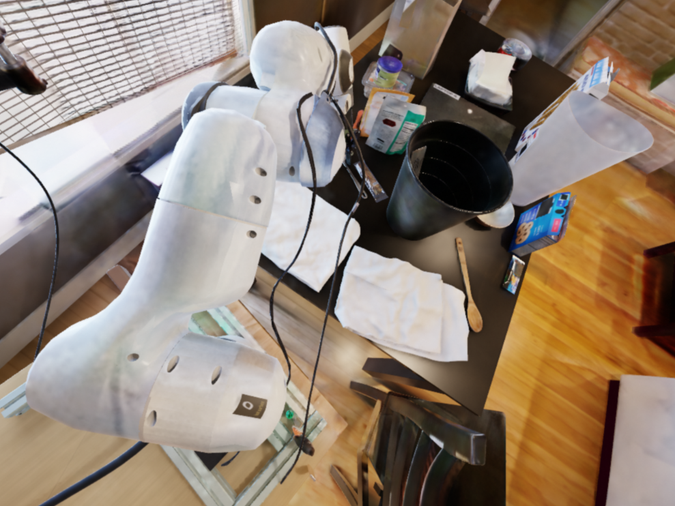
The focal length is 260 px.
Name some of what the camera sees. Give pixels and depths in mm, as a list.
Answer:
- black bin (454, 183): 794 mm
- white towel (393, 306): 735 mm
- black chair (431, 468): 462 mm
- translucent white bin (553, 151): 779 mm
- shiny snack packet (512, 273): 855 mm
- wooden spoon (474, 320): 786 mm

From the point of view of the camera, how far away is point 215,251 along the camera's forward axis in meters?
0.238

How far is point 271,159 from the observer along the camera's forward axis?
271mm

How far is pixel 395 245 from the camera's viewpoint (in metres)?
0.830

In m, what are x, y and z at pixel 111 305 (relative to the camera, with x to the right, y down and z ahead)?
(-0.218, 0.051, 0.249)

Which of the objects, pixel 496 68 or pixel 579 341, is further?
pixel 579 341

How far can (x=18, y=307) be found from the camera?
1.027 meters

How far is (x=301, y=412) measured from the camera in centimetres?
59.1

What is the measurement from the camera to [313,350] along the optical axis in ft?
4.523

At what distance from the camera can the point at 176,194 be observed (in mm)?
232

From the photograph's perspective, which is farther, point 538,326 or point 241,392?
point 538,326

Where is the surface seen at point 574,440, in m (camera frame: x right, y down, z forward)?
(1.327, 1.057, 1.482)

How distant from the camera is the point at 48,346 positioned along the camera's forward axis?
24.3 centimetres

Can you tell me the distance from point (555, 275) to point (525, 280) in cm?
26.7

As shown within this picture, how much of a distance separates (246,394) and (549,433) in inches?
77.00

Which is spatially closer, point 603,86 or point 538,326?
point 603,86

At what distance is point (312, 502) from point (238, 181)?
4.871 ft

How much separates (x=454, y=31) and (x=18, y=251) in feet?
6.908
